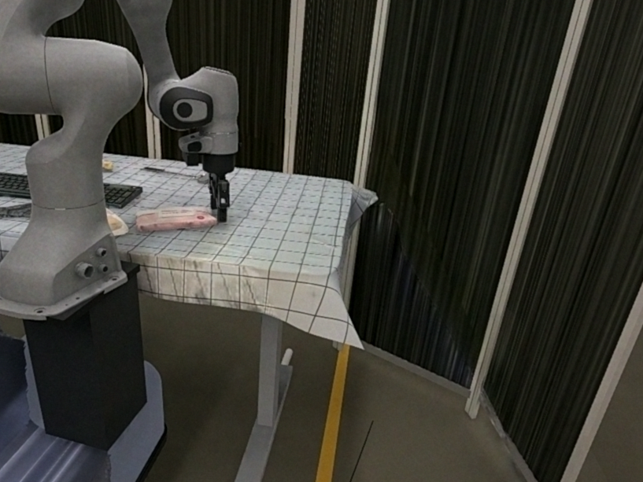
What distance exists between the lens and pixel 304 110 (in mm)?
1978

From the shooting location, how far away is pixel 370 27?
1.503 metres

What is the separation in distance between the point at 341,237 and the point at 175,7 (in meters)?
1.276

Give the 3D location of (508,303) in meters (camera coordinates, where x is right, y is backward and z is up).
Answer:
(0.575, -1.462, -0.192)

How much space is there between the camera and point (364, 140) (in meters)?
1.600

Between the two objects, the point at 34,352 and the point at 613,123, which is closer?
the point at 34,352

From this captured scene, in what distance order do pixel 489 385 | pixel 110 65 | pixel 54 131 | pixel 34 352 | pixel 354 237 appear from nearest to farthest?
pixel 110 65
pixel 34 352
pixel 489 385
pixel 354 237
pixel 54 131

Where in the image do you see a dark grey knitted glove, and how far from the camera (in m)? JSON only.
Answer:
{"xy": [22, 210], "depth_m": 1.050}

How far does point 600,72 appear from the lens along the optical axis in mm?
1121

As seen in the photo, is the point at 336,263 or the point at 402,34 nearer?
the point at 336,263

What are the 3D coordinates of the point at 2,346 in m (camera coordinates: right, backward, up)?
(-0.588, -0.828, -0.194)

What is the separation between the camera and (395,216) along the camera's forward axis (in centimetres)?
162.0

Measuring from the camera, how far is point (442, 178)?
1.491 metres

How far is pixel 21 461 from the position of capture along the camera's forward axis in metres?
0.857

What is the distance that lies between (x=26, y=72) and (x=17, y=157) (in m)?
1.041

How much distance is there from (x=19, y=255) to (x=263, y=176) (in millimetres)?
895

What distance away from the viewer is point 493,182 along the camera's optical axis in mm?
1410

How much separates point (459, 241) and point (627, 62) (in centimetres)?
65.0
